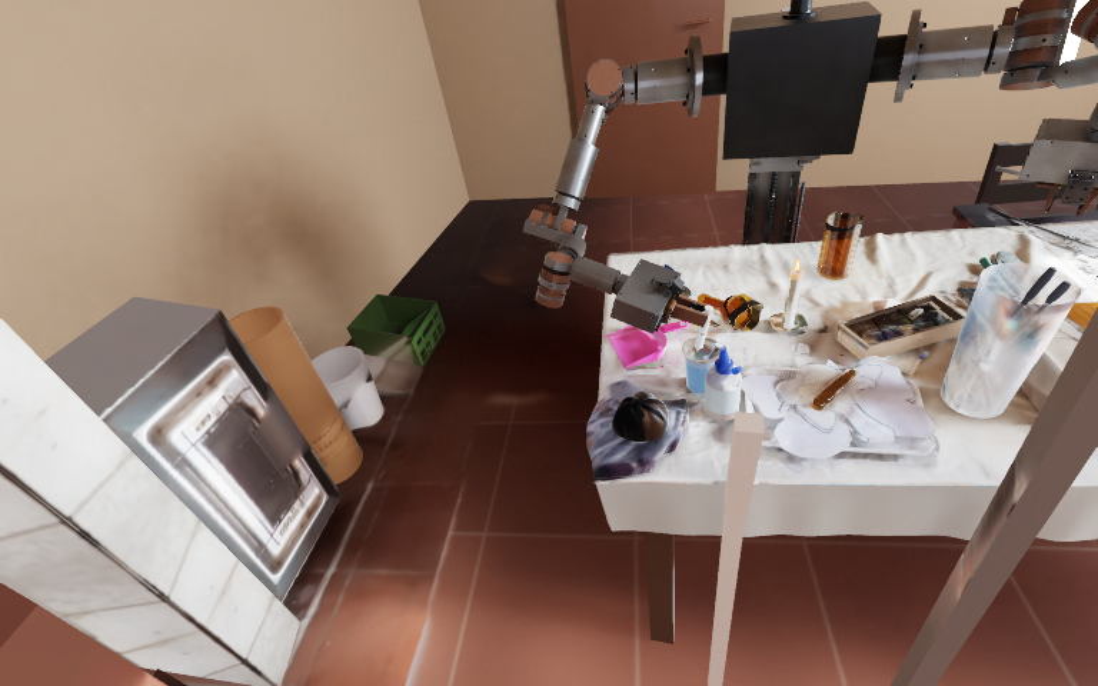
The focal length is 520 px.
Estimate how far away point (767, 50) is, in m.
1.11
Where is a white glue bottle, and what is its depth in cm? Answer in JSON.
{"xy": [721, 405], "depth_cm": 93.6}
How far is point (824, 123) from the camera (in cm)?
116.7
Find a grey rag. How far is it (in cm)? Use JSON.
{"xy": [609, 446], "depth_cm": 93.6}
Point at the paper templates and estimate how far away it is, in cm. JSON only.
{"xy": [882, 408], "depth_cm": 90.9}
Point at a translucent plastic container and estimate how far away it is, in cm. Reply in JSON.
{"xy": [975, 386], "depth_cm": 85.2}
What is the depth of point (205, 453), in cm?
133.5
